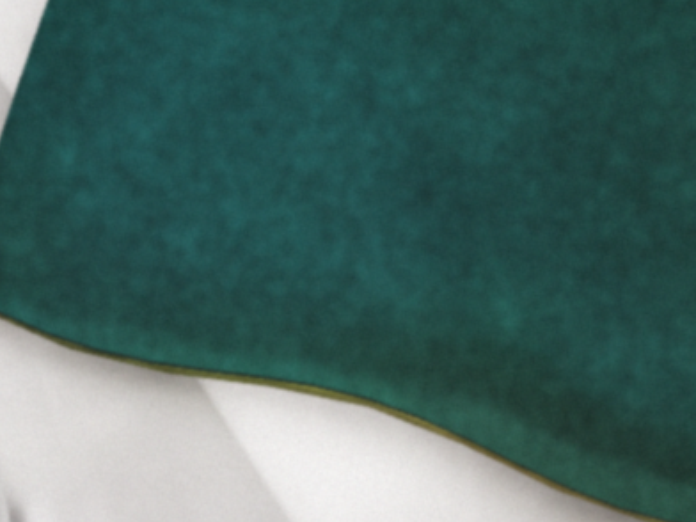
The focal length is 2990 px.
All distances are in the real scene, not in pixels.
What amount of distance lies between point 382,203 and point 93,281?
0.040 meters

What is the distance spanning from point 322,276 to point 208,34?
0.119 feet

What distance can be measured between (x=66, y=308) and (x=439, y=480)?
55 millimetres

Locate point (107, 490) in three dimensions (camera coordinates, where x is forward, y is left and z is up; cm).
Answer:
(40.1, 3.2, -3.1)

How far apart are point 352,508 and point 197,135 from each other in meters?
0.054

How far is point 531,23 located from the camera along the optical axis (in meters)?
0.398

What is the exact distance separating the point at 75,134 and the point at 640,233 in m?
0.076

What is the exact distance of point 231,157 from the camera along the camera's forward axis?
396 millimetres

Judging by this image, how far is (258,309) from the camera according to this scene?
39.3 centimetres

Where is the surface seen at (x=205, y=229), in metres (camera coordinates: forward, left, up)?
(0.395, 0.019, 0.004)

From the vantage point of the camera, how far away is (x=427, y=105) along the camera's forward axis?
0.396 meters

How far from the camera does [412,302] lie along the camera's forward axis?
0.392 meters

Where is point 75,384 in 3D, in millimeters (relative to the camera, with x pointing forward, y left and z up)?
(404, 37, -17)

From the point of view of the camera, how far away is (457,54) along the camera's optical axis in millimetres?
397

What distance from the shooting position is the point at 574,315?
1.281ft

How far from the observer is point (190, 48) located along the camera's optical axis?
39.9 centimetres

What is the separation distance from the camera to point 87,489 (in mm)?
401
